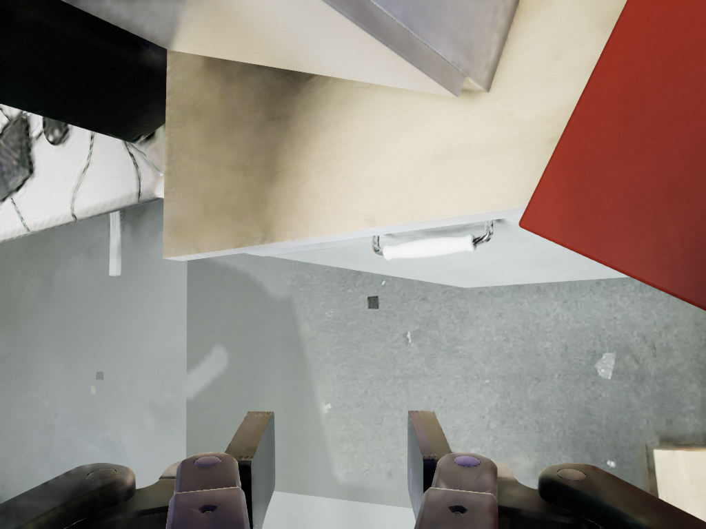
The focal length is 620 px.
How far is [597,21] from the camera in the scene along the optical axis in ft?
1.49

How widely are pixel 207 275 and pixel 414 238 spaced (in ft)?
4.58

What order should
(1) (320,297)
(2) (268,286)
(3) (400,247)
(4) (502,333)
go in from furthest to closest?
(2) (268,286)
(1) (320,297)
(4) (502,333)
(3) (400,247)

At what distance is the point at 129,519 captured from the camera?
0.371 feet

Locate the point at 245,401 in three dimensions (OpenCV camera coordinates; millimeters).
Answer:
(-322, 410, 1849)

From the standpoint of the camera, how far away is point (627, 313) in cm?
124.8

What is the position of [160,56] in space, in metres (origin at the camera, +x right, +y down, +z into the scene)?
(-0.279, -0.301, 0.896)

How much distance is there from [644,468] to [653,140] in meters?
1.02

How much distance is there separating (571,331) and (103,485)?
130.3 centimetres

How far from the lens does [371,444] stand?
1.57 metres

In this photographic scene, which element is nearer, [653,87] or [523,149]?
[653,87]

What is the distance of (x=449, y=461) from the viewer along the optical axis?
123 mm

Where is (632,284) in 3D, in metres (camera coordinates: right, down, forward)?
(0.563, 0.041, 1.247)

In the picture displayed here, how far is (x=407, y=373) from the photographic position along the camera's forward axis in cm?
153.2

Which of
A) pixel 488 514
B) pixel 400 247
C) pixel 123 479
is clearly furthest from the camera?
pixel 400 247

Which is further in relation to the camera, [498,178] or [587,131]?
[498,178]

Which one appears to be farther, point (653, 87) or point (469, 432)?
point (469, 432)

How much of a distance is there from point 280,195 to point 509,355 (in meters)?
0.91

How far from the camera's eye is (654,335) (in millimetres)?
1214

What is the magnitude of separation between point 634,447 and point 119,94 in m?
1.12

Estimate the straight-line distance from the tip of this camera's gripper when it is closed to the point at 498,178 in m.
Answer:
0.36

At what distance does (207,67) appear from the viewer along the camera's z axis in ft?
2.34

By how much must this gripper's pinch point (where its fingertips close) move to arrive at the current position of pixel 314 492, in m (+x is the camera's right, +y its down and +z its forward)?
(-0.100, 0.563, 1.492)

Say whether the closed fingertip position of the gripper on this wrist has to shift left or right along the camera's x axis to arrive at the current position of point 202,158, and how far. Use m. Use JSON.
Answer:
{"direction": "left", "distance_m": 0.168}

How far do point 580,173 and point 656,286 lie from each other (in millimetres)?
87

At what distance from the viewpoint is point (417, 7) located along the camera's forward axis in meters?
0.40

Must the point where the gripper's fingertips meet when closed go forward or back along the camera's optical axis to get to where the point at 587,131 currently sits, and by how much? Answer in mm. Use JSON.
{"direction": "forward", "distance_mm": 240}
